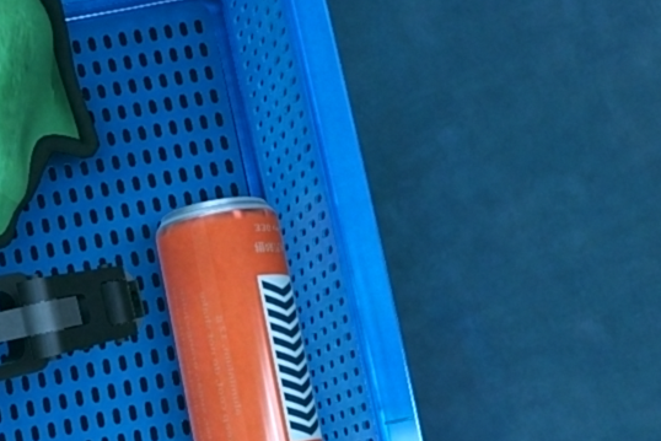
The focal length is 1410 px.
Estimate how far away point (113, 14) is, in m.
0.691
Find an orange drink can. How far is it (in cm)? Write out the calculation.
Pixel: (203, 279)
Edge pixels: (181, 376), (304, 351)
Apparent size = sqrt((304 - 181)^2 + (376 - 351)^2) = 126 px
Physical size ≈ 5.6 cm
Depth = focal length * physical size / apparent size = 1410 * 5.6 / 126 = 62.7 cm
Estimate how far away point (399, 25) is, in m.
0.718
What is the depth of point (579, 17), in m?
0.733
